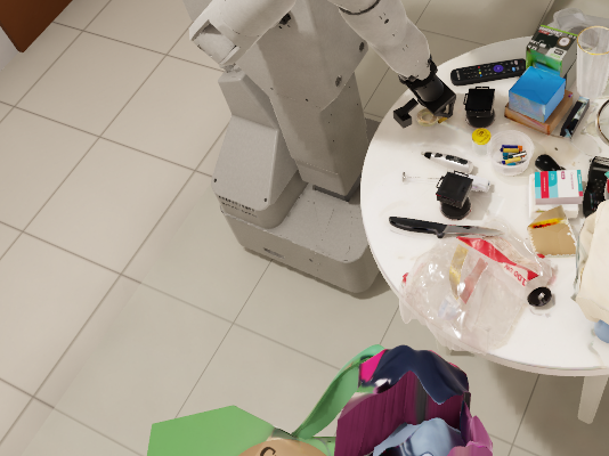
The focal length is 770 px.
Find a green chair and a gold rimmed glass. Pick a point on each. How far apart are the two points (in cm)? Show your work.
Green chair: at (177, 455), depth ≈ 176.7 cm
Gold rimmed glass: at (593, 59), depth ≈ 168.4 cm
Gap in the image plane ≈ 128.5 cm
Depth gap = 176.7 − 168.4 = 8.3 cm
Straight-line distance = √(gap in the image plane² + depth gap²) = √(128.5² + 8.3²) = 128.8 cm
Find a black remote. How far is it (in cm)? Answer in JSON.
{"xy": [468, 74], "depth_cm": 188.2}
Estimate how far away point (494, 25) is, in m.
2.997
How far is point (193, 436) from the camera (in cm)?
178.8
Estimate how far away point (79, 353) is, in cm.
243.1
